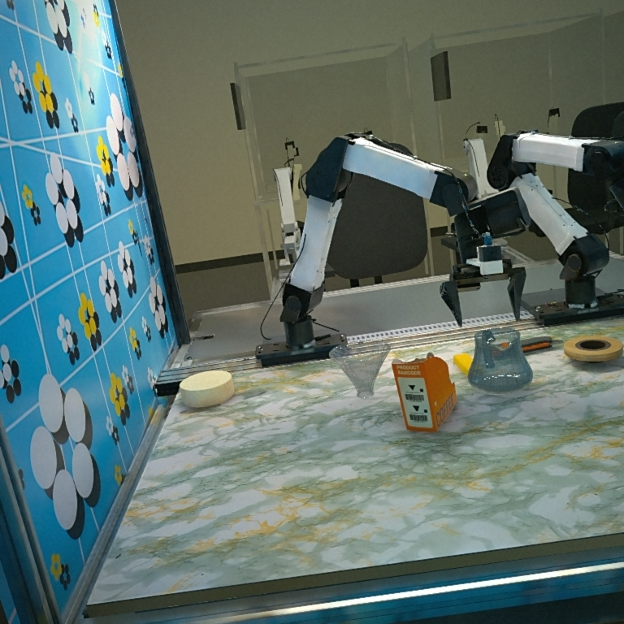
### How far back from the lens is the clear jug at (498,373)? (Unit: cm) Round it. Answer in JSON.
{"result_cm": 113}

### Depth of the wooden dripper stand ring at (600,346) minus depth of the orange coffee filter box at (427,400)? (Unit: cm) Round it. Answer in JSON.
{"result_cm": 21}

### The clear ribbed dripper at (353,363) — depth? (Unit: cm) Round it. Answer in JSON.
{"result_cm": 116}

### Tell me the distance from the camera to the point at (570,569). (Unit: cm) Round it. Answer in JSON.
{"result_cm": 74}

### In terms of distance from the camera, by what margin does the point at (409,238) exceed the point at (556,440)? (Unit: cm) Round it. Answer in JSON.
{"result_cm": 198}

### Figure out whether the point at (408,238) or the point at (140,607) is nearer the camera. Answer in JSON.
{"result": "point at (140,607)"}

